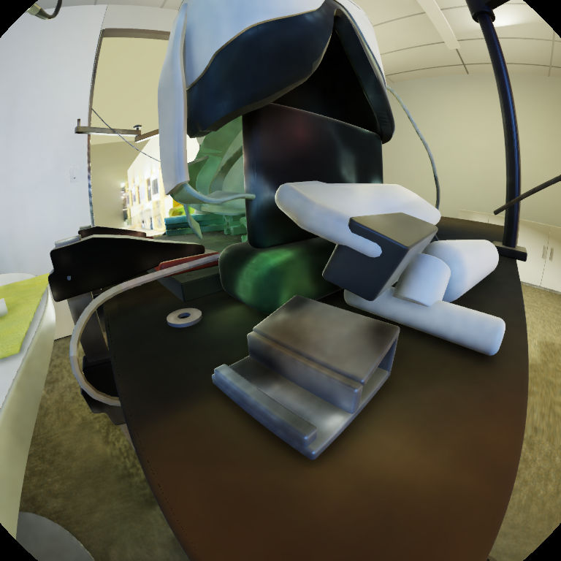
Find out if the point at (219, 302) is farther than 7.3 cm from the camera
yes
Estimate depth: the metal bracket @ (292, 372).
It's about 7 cm away.
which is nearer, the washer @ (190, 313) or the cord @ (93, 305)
The cord.
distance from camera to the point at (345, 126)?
Around 15 cm.
